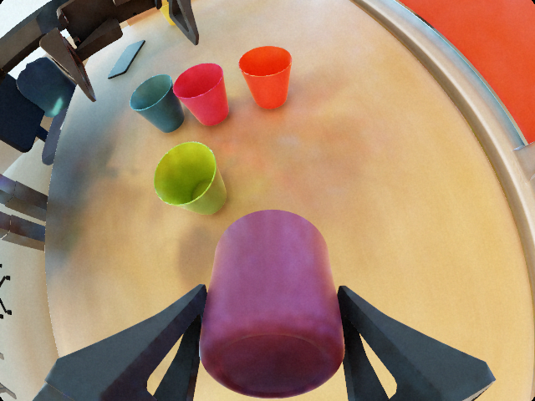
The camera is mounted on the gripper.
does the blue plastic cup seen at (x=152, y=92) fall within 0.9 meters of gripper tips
yes
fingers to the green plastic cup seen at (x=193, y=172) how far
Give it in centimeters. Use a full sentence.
The gap between the jaw tips and the green plastic cup seen at (x=193, y=172) is about 23.2 centimeters.
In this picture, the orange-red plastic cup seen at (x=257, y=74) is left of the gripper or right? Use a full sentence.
Relative to my fingers, the orange-red plastic cup seen at (x=257, y=74) is on my left.
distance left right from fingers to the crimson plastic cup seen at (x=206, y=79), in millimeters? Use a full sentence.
The side-to-side move that centers the gripper on the crimson plastic cup seen at (x=206, y=79) is 104 millimeters to the left.
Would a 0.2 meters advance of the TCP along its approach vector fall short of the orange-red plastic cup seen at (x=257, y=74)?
yes
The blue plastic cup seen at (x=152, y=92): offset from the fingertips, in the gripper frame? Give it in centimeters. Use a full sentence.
Go 20.2 centimeters to the left, 13.2 centimeters up and 28.7 centimeters forward.
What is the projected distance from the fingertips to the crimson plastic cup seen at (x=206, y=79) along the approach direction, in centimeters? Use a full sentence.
Ignoring sideways offset, the crimson plastic cup seen at (x=206, y=79) is ahead of the fingertips along the gripper's axis by 28.8 centimeters.
